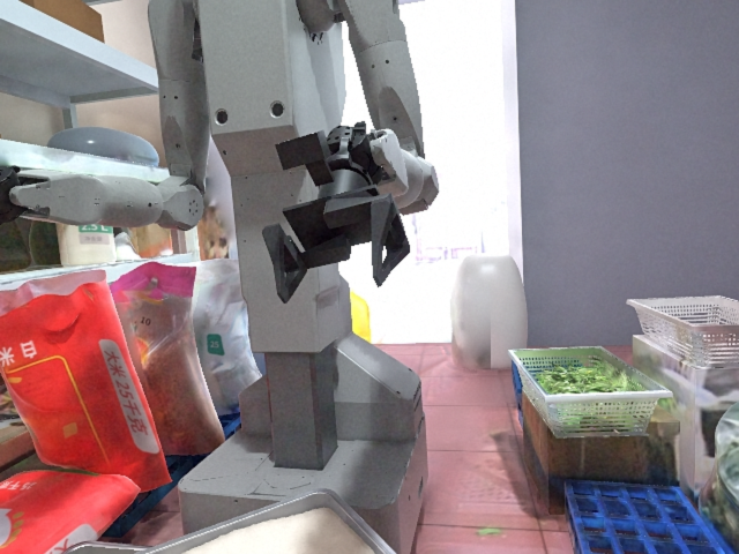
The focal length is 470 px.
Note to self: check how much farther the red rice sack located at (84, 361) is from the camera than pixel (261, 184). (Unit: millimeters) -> 152 millimetres
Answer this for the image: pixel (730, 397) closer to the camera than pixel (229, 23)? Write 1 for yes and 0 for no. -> 0
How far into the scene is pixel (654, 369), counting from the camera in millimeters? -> 1434 millimetres
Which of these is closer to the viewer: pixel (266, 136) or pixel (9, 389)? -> pixel (266, 136)
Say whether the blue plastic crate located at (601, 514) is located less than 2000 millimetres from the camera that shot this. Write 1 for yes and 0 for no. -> 1
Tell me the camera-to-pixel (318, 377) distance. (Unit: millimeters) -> 1062 millimetres
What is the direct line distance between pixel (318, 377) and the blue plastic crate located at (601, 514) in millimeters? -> 715 millimetres
